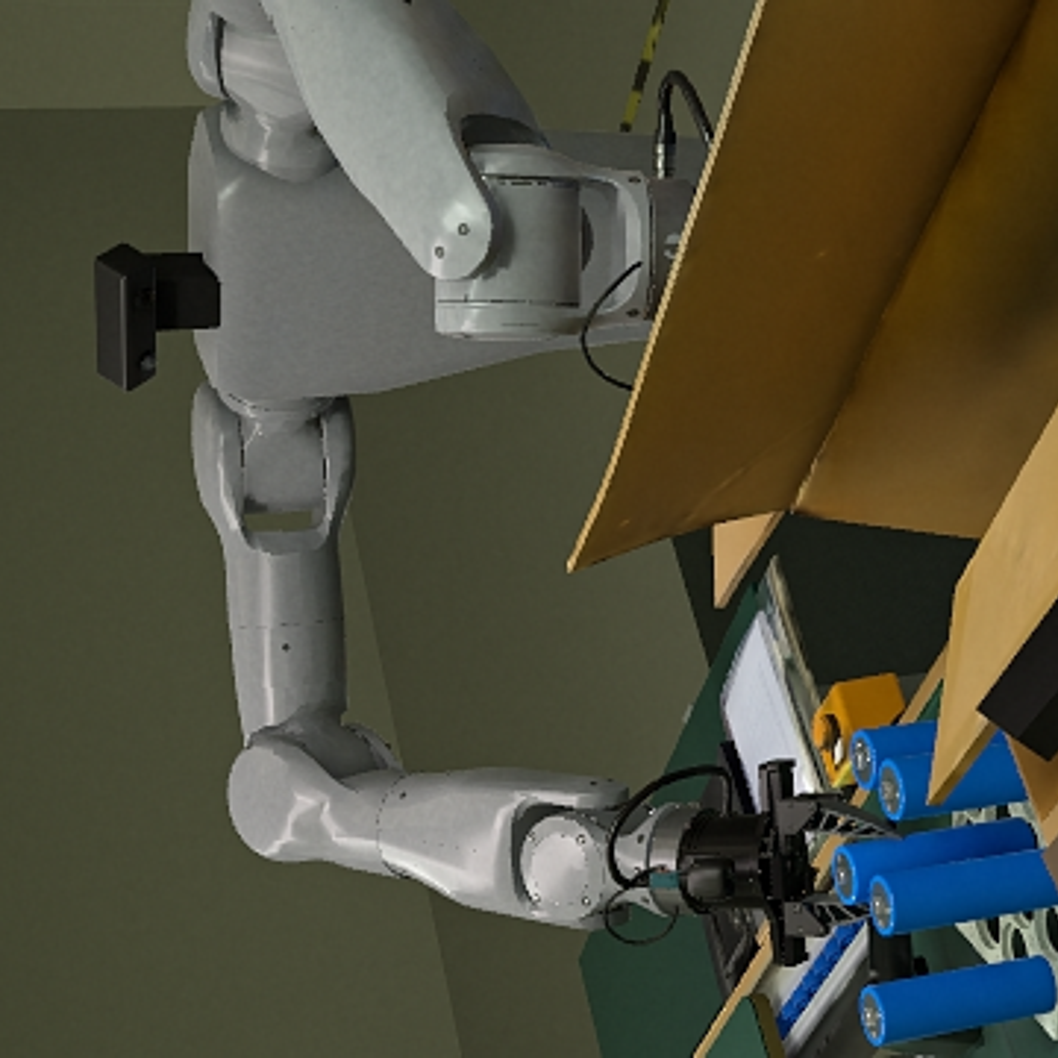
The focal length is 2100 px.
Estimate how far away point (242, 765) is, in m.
1.697
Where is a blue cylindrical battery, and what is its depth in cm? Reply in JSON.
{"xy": [1003, 994], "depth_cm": 142.2}
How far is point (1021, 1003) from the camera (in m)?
1.427
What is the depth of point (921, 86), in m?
0.917
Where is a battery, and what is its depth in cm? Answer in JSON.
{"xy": [936, 906], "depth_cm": 137.0}
